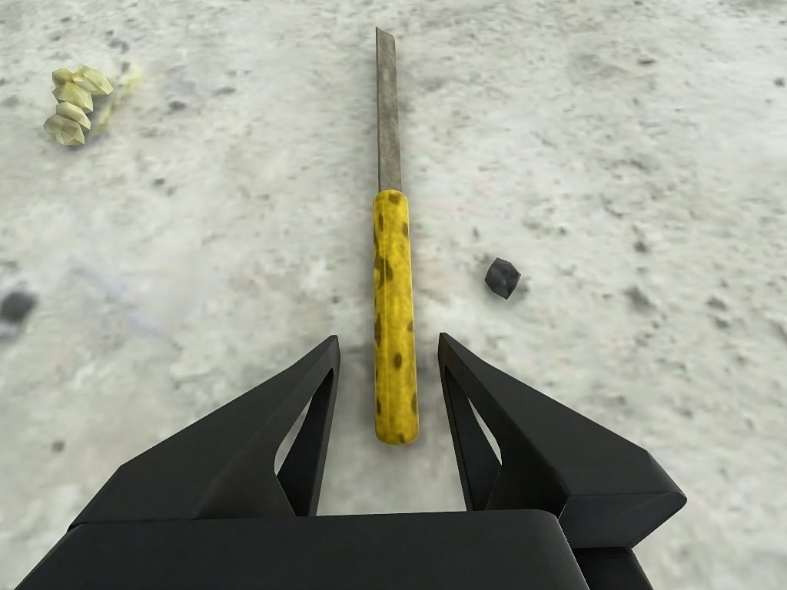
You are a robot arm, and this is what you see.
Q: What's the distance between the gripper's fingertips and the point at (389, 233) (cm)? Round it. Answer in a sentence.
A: The separation between the fingertips and the point at (389, 233) measures 5 cm.
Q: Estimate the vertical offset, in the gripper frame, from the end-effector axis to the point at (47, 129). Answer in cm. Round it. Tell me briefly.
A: The gripper should go 9 cm up.
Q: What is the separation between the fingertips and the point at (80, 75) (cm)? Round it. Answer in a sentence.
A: The Euclidean distance from the gripper fingertips to the point at (80, 75) is 23 cm.
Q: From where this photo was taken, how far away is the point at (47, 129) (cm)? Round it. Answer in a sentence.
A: The distance from the camera to the point at (47, 129) is 14 cm.
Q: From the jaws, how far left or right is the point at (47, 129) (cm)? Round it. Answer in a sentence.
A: Centering the tool tip on the point at (47, 129) calls for a sideways translation of 19 cm to the left.
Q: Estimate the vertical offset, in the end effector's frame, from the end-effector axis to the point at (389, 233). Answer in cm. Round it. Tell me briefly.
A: It's 5 cm up in the gripper's frame.
